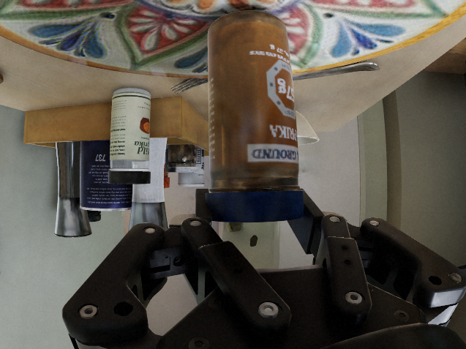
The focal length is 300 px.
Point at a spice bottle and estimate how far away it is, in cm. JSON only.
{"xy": [250, 99], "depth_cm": 13.7}
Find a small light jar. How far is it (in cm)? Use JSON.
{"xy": [137, 133], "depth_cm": 33.0}
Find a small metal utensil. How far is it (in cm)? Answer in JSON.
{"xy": [328, 72], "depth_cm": 25.4}
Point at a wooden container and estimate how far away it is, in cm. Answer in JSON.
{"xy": [68, 120], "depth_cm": 40.4}
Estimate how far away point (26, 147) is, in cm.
44.0
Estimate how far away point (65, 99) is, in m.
0.37
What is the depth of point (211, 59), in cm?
15.5
